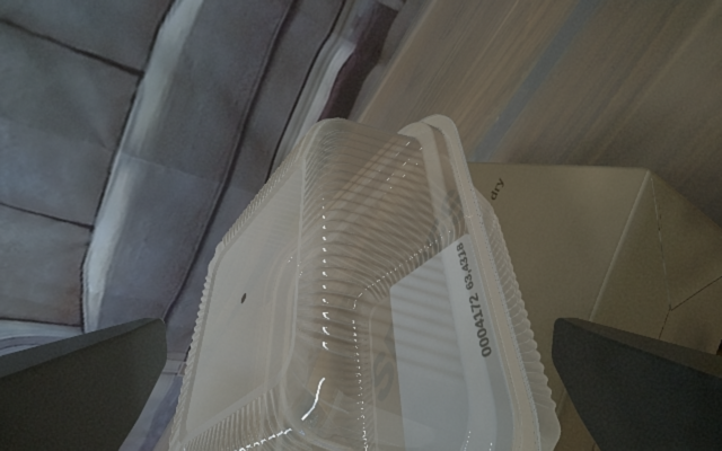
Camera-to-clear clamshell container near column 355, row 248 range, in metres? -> The clear clamshell container near column 355, row 248 appears at a camera distance of 0.112 metres.
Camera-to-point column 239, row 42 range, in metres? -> Point column 239, row 42 appears at a camera distance of 0.510 metres.
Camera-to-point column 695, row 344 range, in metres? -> Point column 695, row 344 appears at a camera distance of 0.167 metres.
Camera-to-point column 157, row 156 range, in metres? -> Point column 157, row 156 appears at a camera distance of 0.508 metres.
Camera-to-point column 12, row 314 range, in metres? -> Point column 12, row 314 appears at a camera distance of 0.555 metres.
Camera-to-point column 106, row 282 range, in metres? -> Point column 106, row 282 appears at a camera distance of 0.568 metres.
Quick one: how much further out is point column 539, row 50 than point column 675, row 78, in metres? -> Relative to point column 675, row 78, point column 539, row 50 is further back by 0.097 metres.
